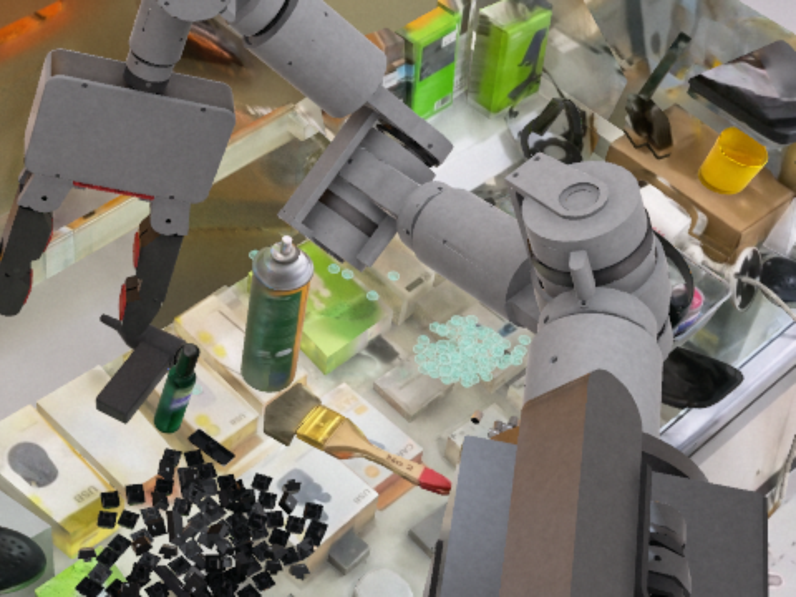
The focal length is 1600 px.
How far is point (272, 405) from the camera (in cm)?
167.2
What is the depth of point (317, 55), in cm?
134.8
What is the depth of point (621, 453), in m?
0.754
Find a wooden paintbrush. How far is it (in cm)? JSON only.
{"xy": [279, 425], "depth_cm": 165.5}
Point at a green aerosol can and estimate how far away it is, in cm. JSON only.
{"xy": [274, 327], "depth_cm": 161.5}
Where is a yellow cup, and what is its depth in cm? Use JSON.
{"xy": [738, 169], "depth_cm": 180.7}
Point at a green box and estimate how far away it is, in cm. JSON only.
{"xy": [508, 55], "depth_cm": 195.6}
